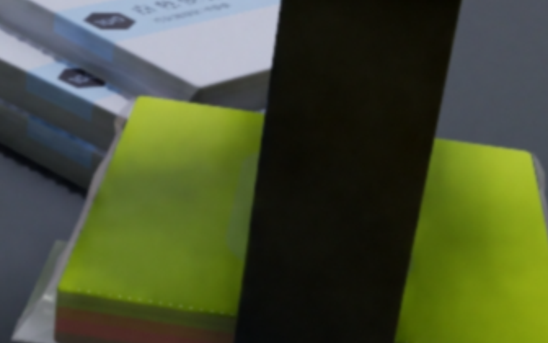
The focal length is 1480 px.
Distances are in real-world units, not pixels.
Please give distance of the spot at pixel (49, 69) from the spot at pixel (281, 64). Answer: 15.6 centimetres.
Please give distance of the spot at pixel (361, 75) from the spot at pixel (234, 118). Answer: 9.4 centimetres.
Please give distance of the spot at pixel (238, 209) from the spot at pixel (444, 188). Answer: 4.1 centimetres.
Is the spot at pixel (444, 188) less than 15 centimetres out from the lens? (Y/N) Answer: N.
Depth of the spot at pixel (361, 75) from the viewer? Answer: 19.4 centimetres.
